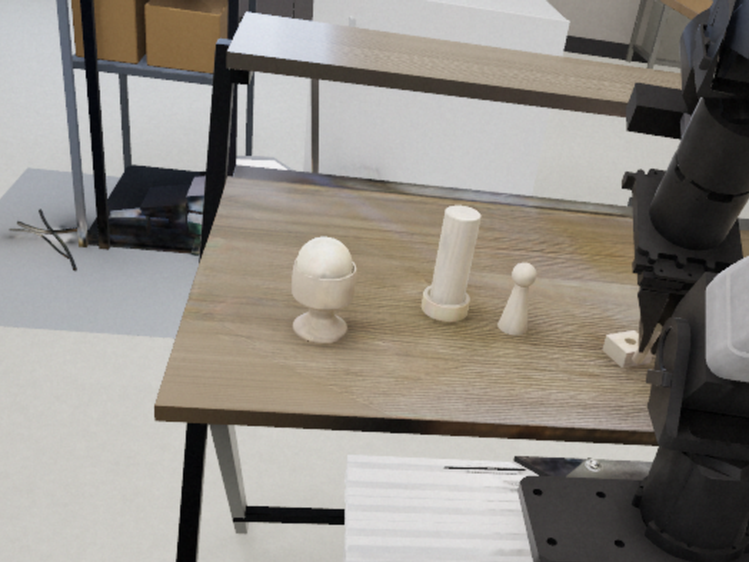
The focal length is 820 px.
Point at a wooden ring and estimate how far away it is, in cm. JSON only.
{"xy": [429, 305], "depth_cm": 67.9}
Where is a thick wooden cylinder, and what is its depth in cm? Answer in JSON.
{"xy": [460, 258], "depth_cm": 65.7}
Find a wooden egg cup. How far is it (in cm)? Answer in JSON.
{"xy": [320, 296], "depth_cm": 60.0}
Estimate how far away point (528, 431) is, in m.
0.582
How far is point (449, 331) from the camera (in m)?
0.672
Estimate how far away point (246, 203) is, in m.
0.818
